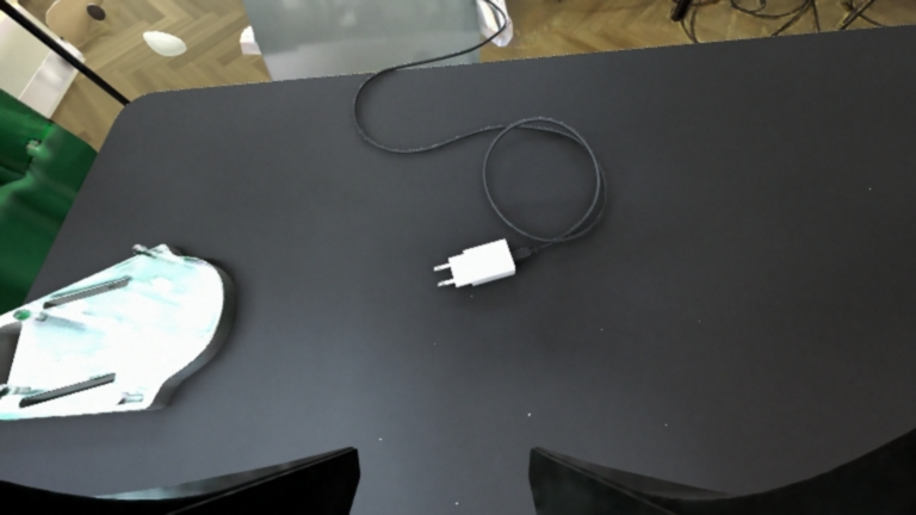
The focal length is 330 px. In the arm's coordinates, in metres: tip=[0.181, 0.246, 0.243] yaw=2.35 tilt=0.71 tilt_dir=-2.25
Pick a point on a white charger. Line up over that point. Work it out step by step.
White charger: pixel (478, 272)
Going straight down, the gripper lands at: (476, 415)
Error right in the image ≈ 0.007 m
Error up in the image ≈ 0.138 m
Image right, in the arm's axes = (cos(yaw), sin(yaw)) = (cos(2.35), sin(2.35)) = (-0.703, 0.711)
Image up, in the arm's axes = (-sin(yaw), cos(yaw)) = (-0.711, -0.703)
Move = error right · image right + error up · image up = 0.007 · (-0.703, 0.711) + 0.138 · (-0.711, -0.703) = (-0.103, -0.092) m
Goal = tip + move = (0.181, 0.246) + (-0.103, -0.092) = (0.078, 0.154) m
Length of the move = √((-0.103)² + (-0.092)²) = 0.138 m
Already lined up (within 0.02 m)? 0.138 ≥ 0.02, so no
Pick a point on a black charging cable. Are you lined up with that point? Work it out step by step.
Black charging cable: pixel (517, 255)
Going straight down, the gripper lands at: (476, 415)
Error right in the image ≈ 0.049 m
Error up in the image ≈ 0.161 m
Image right, in the arm's axes = (cos(yaw), sin(yaw)) = (cos(2.35), sin(2.35)) = (-0.703, 0.711)
Image up, in the arm's axes = (-sin(yaw), cos(yaw)) = (-0.711, -0.703)
Move = error right · image right + error up · image up = 0.049 · (-0.703, 0.711) + 0.161 · (-0.711, -0.703) = (-0.149, -0.078) m
Goal = tip + move = (0.181, 0.246) + (-0.149, -0.078) = (0.032, 0.168) m
Length of the move = √((-0.149)² + (-0.078)²) = 0.168 m
Lined up (within 0.02 m)? 0.168 ≥ 0.02, so no
